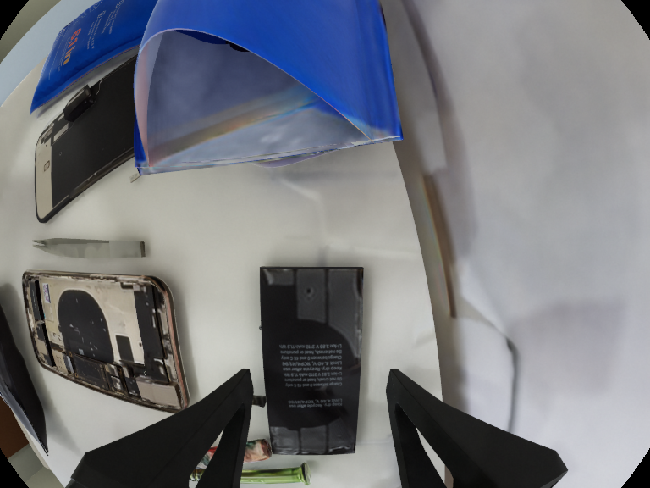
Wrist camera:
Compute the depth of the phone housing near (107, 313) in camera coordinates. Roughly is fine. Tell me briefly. About 0.11 meters from the camera.
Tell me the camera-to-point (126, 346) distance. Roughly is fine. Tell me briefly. It's 0.11 meters away.
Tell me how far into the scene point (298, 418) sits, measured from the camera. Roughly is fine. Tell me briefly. Approximately 0.11 meters.
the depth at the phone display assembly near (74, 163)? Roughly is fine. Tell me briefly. Approximately 0.10 meters.
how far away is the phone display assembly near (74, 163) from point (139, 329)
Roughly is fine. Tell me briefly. Estimated: 0.11 meters.
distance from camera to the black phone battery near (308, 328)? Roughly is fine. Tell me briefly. Depth: 0.11 meters.
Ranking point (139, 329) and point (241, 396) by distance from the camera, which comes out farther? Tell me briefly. My answer is point (139, 329).
